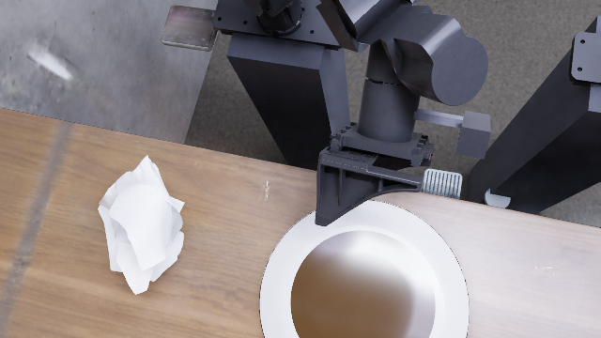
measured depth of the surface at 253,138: 1.632 m
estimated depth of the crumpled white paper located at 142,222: 0.569 m
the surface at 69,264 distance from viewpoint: 0.690 m
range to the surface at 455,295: 0.609 m
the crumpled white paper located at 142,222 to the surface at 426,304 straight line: 0.347 m
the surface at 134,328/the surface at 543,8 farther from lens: the surface at 543,8
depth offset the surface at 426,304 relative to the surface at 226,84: -1.088 m
